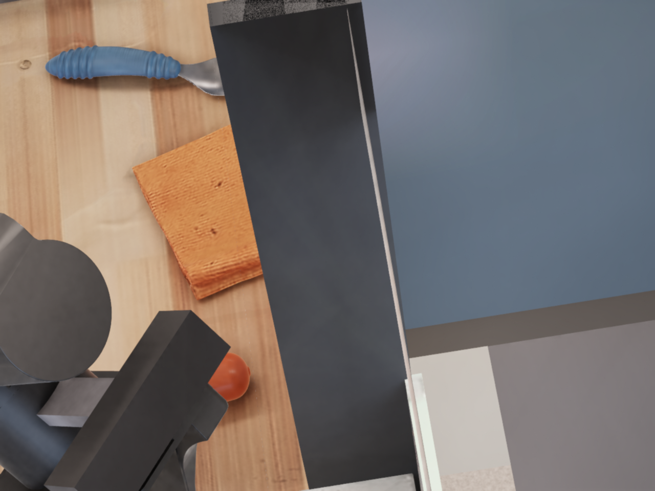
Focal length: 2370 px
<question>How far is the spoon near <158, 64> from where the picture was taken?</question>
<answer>The range from the camera to the spoon near <158, 64> is 1.41 metres.</answer>
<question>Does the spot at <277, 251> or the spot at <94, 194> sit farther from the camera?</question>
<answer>Of the two, the spot at <277, 251> and the spot at <94, 194>, the farther is the spot at <94, 194>.</answer>
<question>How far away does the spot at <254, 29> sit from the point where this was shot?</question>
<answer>Relative to the camera, the spot at <254, 29> sits at a depth of 0.94 metres.</answer>
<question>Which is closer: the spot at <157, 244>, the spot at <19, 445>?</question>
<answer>In the comparison between the spot at <157, 244> and the spot at <19, 445>, the closer to the camera is the spot at <19, 445>.</answer>
